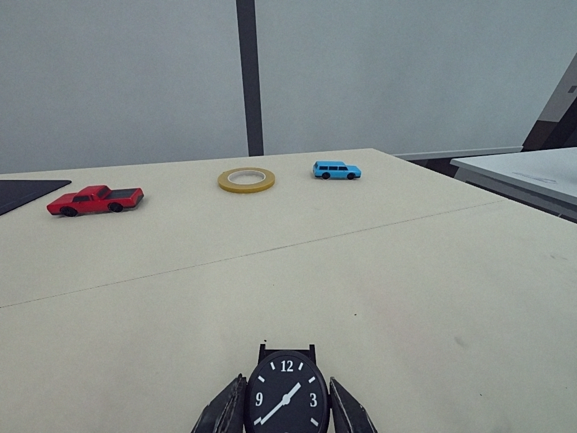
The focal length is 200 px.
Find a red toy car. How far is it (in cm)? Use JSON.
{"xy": [102, 194], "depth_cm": 29.6}
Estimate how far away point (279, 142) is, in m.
0.73
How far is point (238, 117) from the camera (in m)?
0.61
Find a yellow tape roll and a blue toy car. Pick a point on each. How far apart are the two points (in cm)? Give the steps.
Yellow tape roll: at (262, 173), depth ~ 42.6 cm
Blue toy car: at (336, 168), depth ~ 42.2 cm
Difference across the image ~ 16.2 cm
Depth difference = 42.6 - 42.2 = 0.4 cm
Total distance = sqrt(difference across the image**2 + depth difference**2) = sqrt(16.2**2 + 0.4**2) = 16.2 cm
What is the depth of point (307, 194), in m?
0.37
